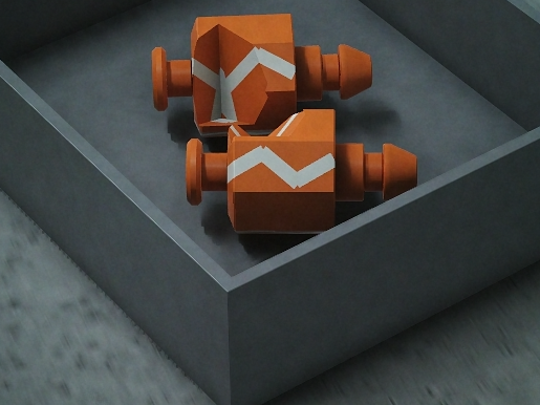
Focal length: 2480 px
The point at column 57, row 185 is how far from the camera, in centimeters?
approximately 51.1 centimeters
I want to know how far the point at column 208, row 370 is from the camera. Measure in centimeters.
approximately 48.5 centimeters
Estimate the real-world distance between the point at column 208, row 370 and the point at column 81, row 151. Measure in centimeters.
approximately 5.1 centimeters
